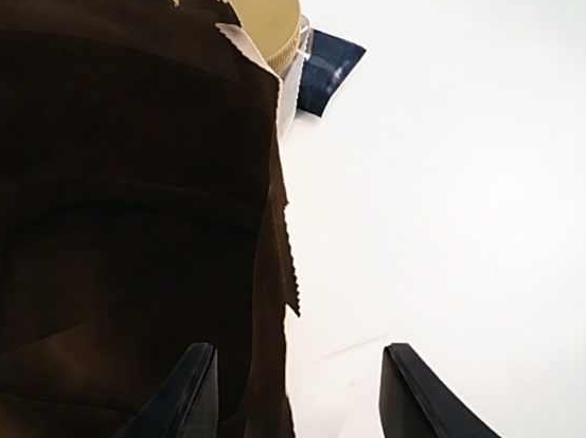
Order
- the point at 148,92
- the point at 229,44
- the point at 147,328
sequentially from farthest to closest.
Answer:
the point at 147,328, the point at 148,92, the point at 229,44

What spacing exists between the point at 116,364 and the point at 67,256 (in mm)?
98

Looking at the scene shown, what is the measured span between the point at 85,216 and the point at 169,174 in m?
0.116

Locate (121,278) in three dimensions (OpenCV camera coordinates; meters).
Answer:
(-0.141, 0.049, 0.377)

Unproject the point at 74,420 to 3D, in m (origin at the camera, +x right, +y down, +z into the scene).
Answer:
(-0.131, 0.121, 0.277)

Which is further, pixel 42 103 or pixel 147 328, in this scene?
pixel 147 328

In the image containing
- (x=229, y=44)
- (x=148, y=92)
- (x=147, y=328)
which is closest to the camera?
(x=229, y=44)

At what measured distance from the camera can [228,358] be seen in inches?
14.34

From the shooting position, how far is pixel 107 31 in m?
0.181

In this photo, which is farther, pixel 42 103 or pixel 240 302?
pixel 240 302

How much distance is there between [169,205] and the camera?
1.275ft

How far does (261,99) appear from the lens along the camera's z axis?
192 millimetres

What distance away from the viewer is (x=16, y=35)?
0.657ft

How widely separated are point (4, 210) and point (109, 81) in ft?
0.592

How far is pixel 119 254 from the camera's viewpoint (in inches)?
15.10

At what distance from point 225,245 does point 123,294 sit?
9.1 centimetres

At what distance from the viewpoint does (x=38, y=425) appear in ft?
0.827

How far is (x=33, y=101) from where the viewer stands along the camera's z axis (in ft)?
0.837

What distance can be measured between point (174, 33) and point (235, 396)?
27.6 cm

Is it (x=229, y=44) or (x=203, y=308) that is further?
(x=203, y=308)

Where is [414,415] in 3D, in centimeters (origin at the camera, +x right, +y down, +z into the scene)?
(2.5, 4.0, 9.7)

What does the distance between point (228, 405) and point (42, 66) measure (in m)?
0.262

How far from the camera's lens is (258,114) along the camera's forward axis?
21.1 cm
